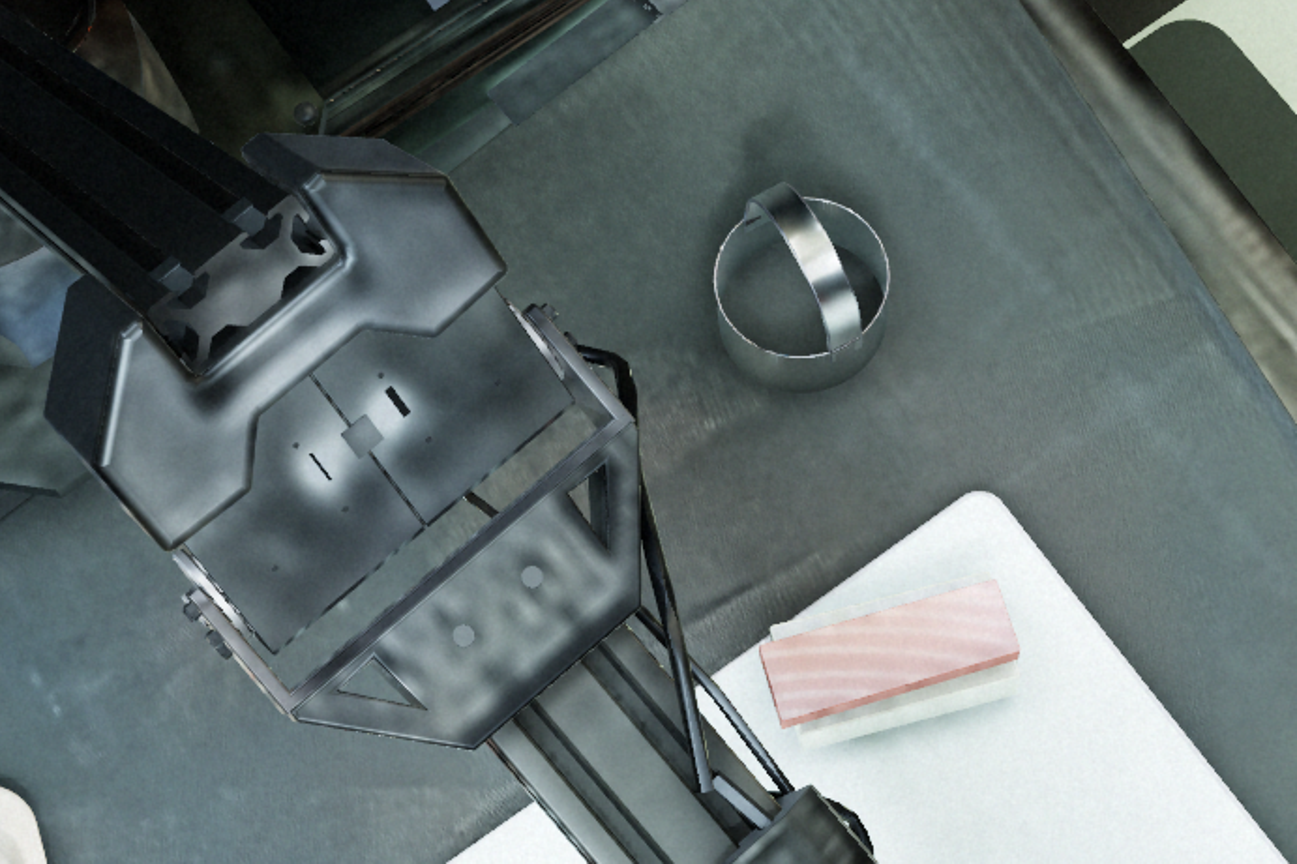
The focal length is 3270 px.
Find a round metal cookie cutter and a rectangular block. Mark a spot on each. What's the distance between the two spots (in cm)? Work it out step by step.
Round metal cookie cutter: at (821, 268), depth ≈ 100.7 cm
Rectangular block: at (913, 647), depth ≈ 99.5 cm
Offset in the image plane ≈ 11.9 cm
Depth offset = 100.7 - 99.5 = 1.2 cm
Distance = √(offset in the image plane² + depth offset²) = √(11.9² + 1.2²) = 12.0 cm
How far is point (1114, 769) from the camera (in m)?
1.013
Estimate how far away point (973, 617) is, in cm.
99.7
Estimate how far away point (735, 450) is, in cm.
106.3
